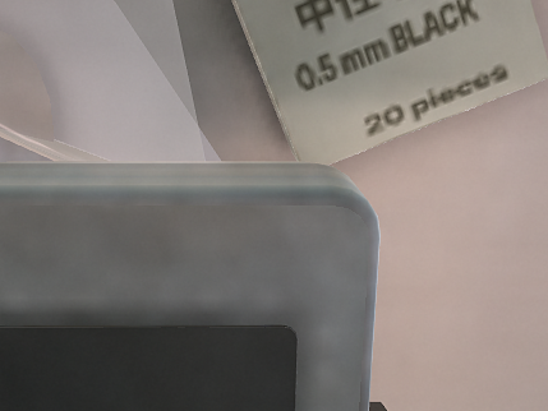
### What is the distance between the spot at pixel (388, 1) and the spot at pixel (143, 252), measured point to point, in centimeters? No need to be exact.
12 centimeters.

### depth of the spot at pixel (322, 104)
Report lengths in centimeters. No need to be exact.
15 centimeters.

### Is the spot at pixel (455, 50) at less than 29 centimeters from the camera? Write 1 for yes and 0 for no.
1

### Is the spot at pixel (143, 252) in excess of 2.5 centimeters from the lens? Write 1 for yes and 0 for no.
1

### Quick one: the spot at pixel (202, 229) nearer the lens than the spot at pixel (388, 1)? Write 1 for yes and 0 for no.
1

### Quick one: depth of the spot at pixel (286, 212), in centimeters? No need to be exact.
5 centimeters.

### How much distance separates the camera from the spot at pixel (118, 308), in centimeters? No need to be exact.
5 centimeters.

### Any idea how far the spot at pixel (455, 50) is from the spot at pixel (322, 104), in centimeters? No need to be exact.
4 centimeters.

